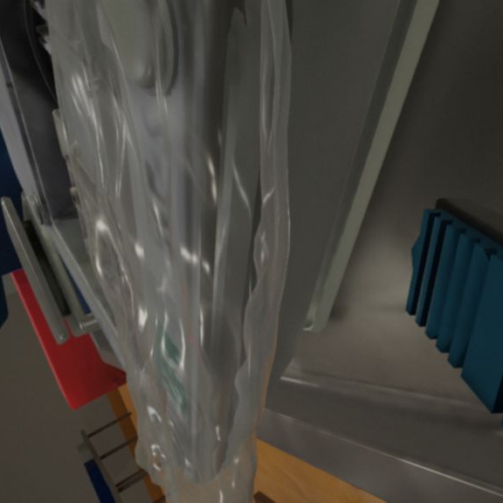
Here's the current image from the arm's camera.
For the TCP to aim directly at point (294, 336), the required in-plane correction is 1.8 in right and 3.7 in down.
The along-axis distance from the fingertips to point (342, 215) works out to 5.4 in.
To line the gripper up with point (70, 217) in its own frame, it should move 3.6 in left and 2.8 in down.
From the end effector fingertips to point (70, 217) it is 10.5 in.
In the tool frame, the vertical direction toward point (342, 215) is down.
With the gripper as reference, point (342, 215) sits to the right.
